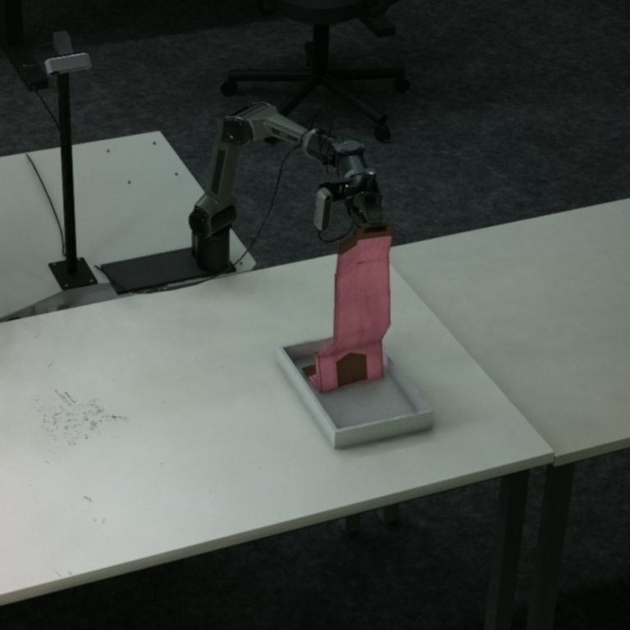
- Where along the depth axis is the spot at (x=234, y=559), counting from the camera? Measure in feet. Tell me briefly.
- It's roughly 14.5 feet from the lens.
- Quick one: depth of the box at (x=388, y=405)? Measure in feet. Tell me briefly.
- 12.0 feet.
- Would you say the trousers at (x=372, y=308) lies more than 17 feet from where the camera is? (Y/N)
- N
